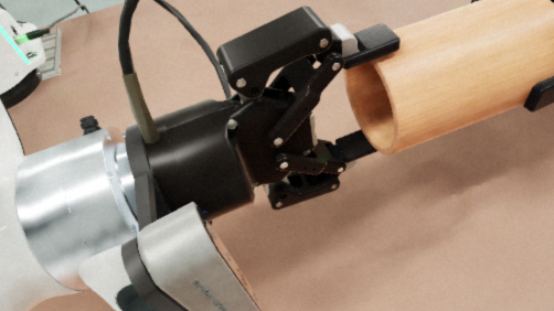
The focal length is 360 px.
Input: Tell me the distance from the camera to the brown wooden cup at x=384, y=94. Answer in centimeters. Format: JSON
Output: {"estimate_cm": 28.4}
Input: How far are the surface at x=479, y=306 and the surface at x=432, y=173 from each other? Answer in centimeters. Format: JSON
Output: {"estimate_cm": 14.9}
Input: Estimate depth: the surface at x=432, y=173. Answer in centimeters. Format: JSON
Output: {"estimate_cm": 42.2}
